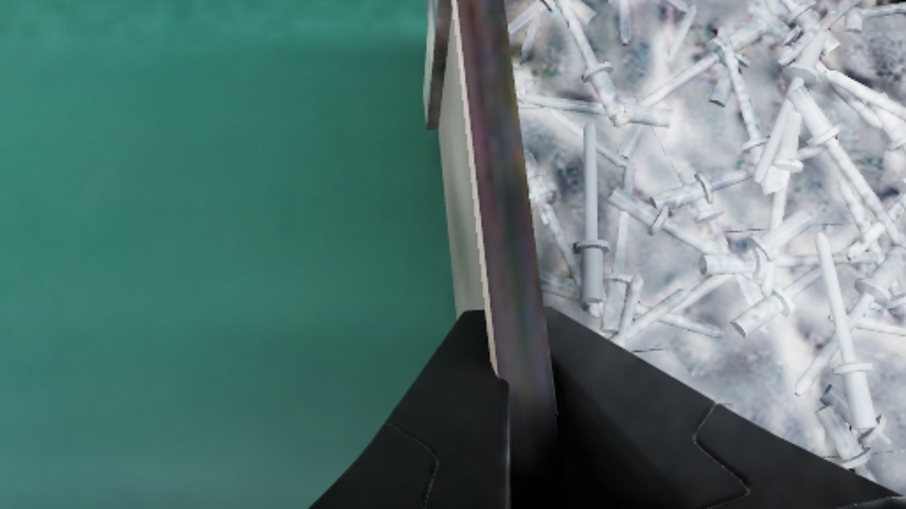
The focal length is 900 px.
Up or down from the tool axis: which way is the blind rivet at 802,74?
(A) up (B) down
(A)
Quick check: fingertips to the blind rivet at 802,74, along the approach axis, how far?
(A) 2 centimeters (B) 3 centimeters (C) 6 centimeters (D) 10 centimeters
(B)
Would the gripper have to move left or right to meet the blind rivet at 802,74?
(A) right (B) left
(A)
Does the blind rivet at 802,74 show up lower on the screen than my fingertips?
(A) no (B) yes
(A)
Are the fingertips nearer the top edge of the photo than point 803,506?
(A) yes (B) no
(A)
